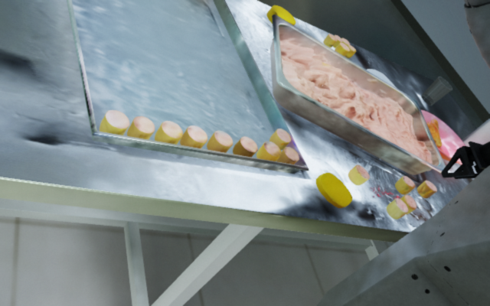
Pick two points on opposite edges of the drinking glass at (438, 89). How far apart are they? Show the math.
Physical size ≈ 10.4 cm
Edge pixels: (426, 102), (447, 81)
Size in the image = √((447 - 426)² + (102 - 81)²) = 30 px
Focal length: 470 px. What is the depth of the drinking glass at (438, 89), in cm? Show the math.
Depth = focal length · physical size / size in the image = 470 · 10.4 / 30 = 162.9 cm
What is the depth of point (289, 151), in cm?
91.7
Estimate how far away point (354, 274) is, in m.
0.795
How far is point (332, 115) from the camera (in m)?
1.077
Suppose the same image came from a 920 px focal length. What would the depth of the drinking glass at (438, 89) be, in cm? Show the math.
Depth = focal length · physical size / size in the image = 920 · 10.4 / 30 = 318.9 cm
